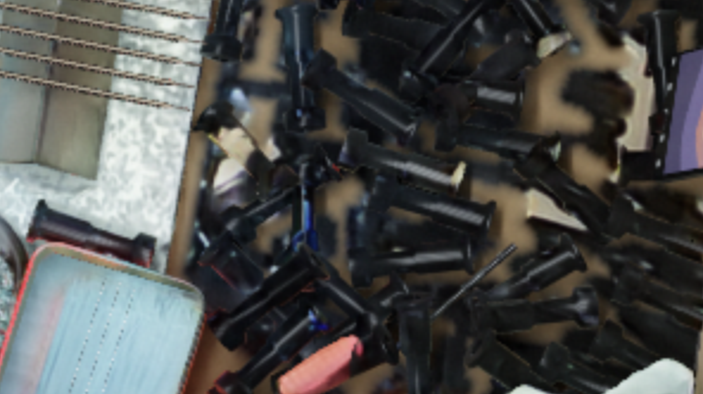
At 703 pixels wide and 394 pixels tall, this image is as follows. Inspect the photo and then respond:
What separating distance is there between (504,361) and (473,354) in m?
0.018

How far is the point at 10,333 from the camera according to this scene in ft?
5.757

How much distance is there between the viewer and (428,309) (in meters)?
1.786

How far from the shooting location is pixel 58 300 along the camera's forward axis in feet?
5.857

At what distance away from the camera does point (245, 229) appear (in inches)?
71.26

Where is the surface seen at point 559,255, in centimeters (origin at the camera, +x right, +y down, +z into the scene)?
(12.1, 3.4, 182.2)

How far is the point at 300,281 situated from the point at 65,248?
13.4 centimetres

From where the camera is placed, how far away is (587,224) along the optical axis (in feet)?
6.011

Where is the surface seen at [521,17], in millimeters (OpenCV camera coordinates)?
(99, -105, 1828)

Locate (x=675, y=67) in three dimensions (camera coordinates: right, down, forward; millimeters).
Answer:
(190, -76, 1834)

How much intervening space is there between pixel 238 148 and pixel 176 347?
124 millimetres

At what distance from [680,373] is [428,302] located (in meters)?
0.148

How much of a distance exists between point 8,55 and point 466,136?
0.269 m

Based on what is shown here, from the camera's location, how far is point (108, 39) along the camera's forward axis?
1818mm

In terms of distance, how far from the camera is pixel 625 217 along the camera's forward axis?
5.955 ft

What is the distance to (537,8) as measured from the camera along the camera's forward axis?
1.821 meters

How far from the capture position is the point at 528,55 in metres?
1.830

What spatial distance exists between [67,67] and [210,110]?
0.289 ft
